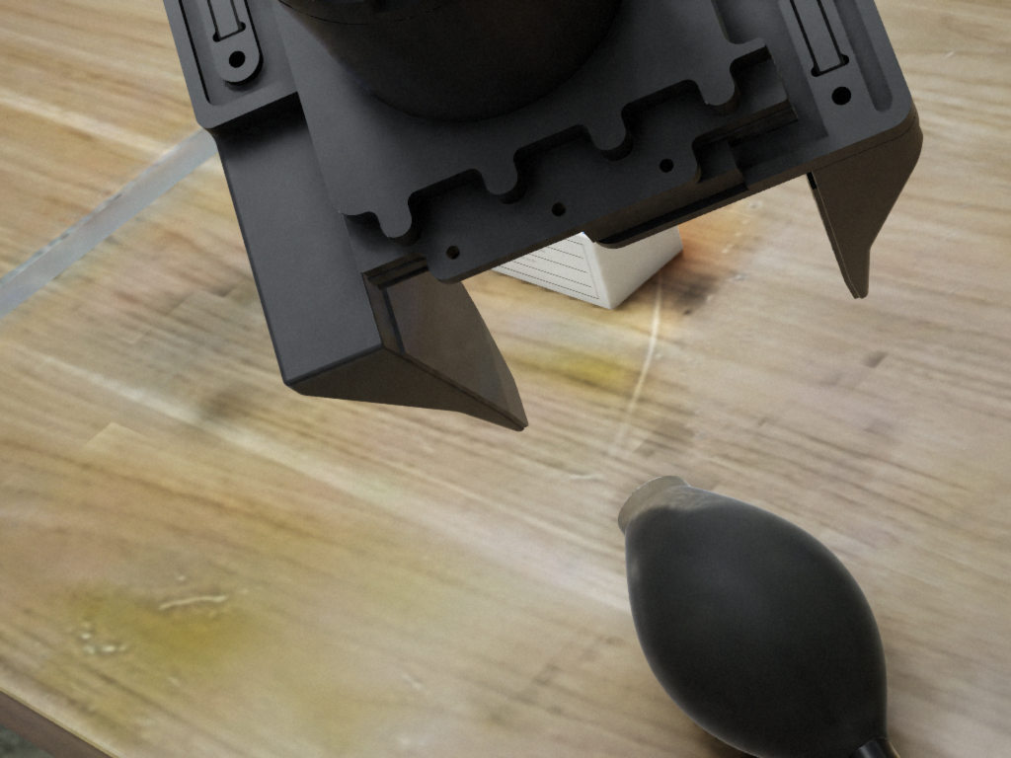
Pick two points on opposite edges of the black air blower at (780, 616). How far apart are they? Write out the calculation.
Real size ≈ 5.6 cm
Endpoints: (638, 638), (868, 603)
Size in the image = √((868 - 638)² + (638 - 603)²) = 233 px
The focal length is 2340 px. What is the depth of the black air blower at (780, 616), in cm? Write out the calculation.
Distance from the camera = focal length · real size / size in the image = 2340 · 5.6 / 233 = 56.2 cm
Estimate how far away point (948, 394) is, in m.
0.662
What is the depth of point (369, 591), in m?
0.662
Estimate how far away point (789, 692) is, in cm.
54.2
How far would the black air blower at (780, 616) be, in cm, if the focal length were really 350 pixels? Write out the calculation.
Distance from the camera = focal length · real size / size in the image = 350 · 5.6 / 233 = 8.4 cm
